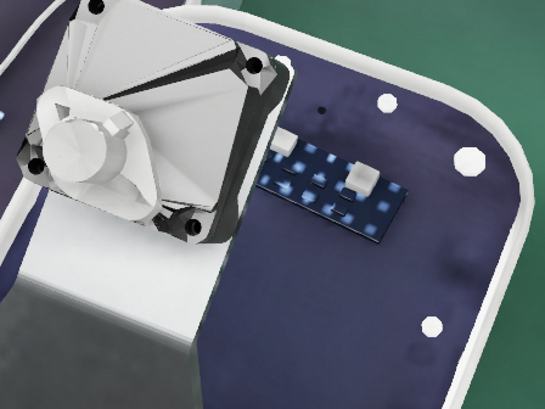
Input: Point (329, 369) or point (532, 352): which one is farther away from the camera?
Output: point (532, 352)
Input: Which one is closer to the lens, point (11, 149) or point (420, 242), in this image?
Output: point (420, 242)
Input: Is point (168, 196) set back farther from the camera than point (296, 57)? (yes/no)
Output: no
